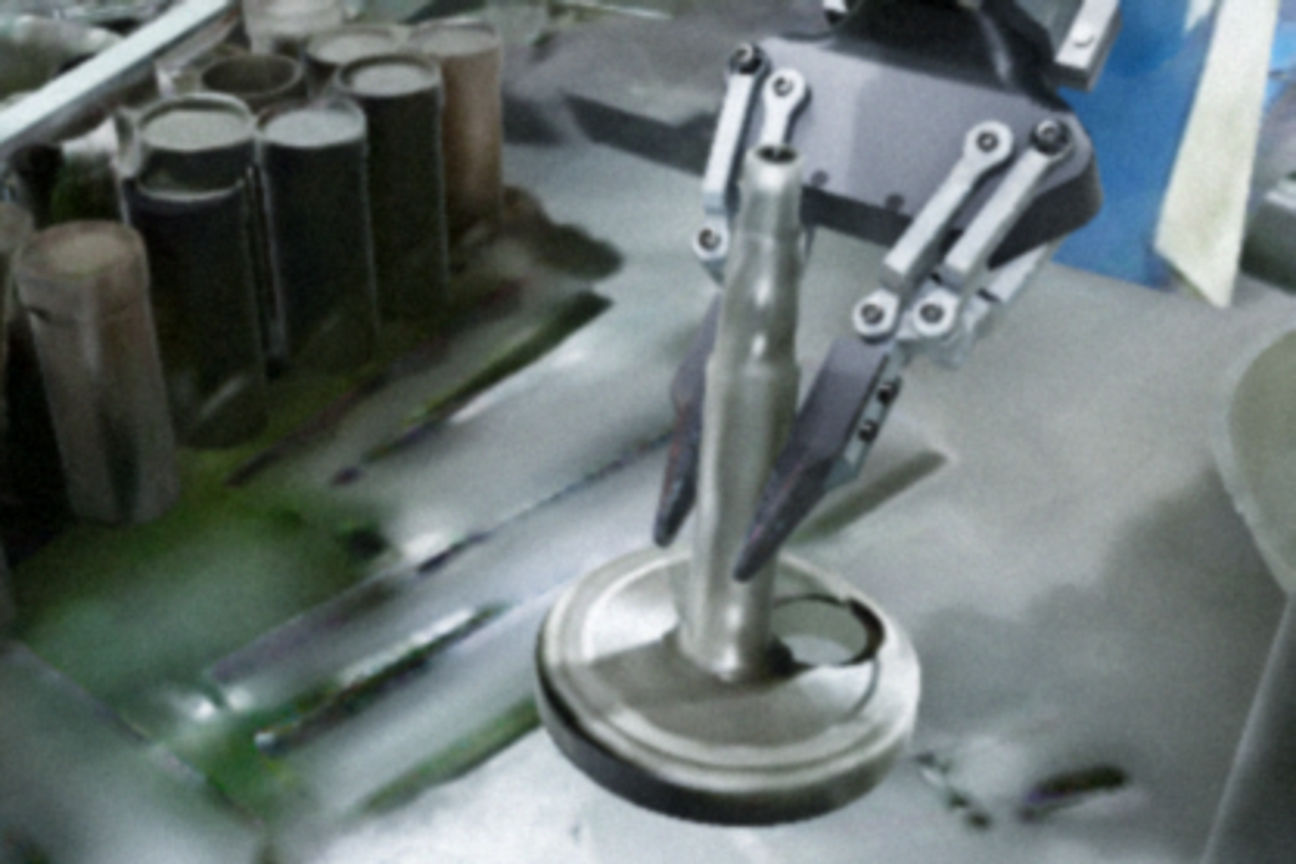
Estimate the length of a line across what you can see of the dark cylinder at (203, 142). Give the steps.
True size ≈ 3.9 cm
Endpoints: (137, 142), (257, 142)
Size in the image = 257 - 137 = 120 px
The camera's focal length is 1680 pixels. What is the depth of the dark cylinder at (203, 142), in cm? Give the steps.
Distance = focal length × true size / size in the image = 1680 × 3.9 / 120 = 54.6 cm
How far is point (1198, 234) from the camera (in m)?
0.65
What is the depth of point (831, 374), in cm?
38.0
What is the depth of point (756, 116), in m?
0.41
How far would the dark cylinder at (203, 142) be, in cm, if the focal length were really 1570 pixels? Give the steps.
Distance = focal length × true size / size in the image = 1570 × 3.9 / 120 = 51.0 cm
